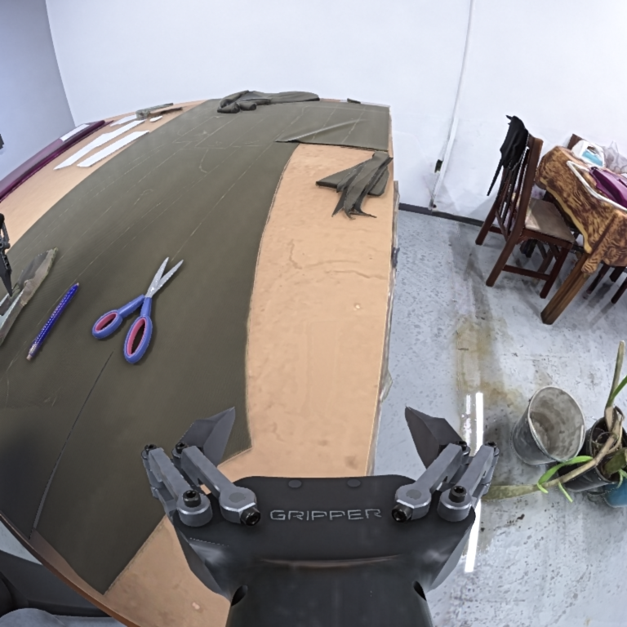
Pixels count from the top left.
The depth of the potted plant seen at (603, 467) is 75.0 centimeters.
The front-to-back separation from the metal spring clamp seen at (26, 291) back to the wooden chair seen at (525, 207) is 81.6 centimeters.
The vector from the metal spring clamp seen at (26, 291) to the wooden chair seen at (525, 207) has a length of 180.8 centimeters.
Compared with the blue handled scissors seen at (100, 323), the grey bucket seen at (548, 414) is farther from the lens by 70.4 centimeters.
